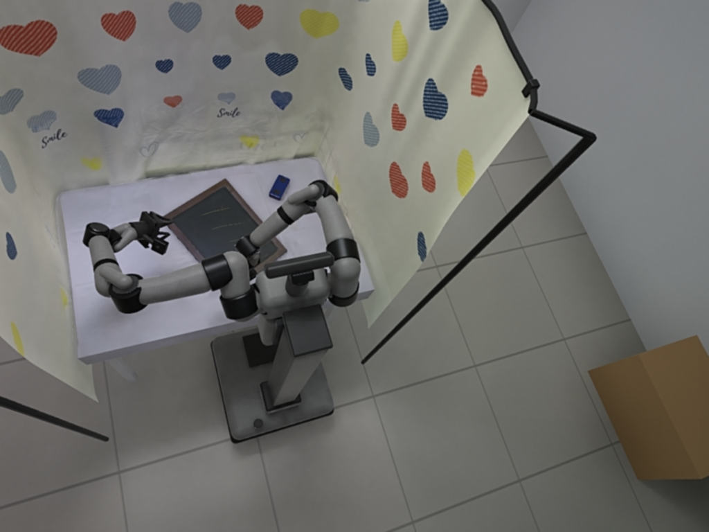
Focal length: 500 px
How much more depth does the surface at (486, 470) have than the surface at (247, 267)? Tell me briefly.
It's 1.18m farther away.
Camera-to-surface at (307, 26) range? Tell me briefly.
That's 1.56m.
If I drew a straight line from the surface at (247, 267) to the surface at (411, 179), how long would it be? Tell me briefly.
Roughly 0.55m in a straight line.
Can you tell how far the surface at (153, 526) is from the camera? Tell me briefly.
Maybe 2.13m.
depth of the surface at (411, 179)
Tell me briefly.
The surface at (411, 179) sits about 1.51m away.
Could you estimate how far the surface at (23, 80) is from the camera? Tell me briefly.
The depth is 1.41m.
